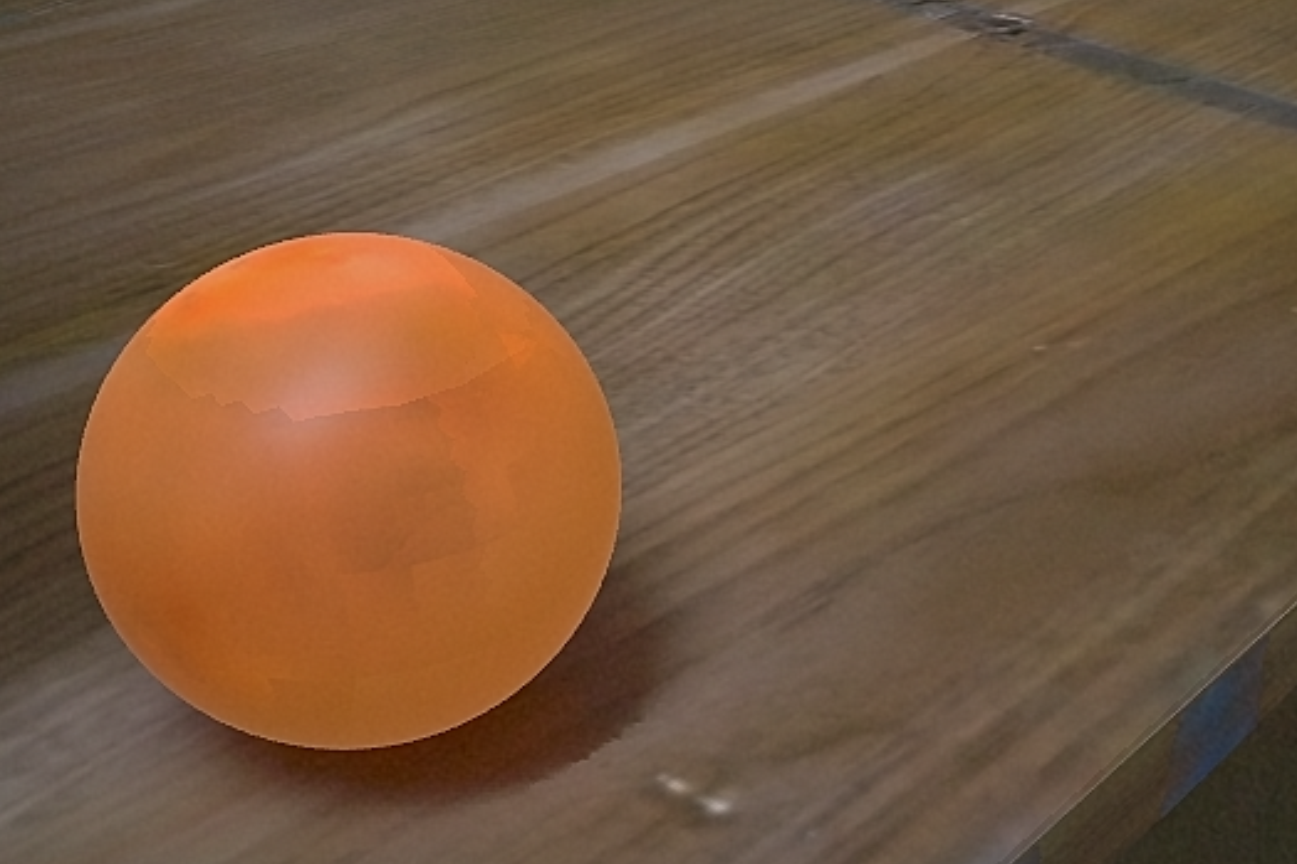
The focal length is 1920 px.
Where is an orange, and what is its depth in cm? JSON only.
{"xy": [295, 456], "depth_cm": 24.6}
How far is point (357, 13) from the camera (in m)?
0.570
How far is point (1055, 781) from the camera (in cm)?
29.3
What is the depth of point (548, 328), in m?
0.277
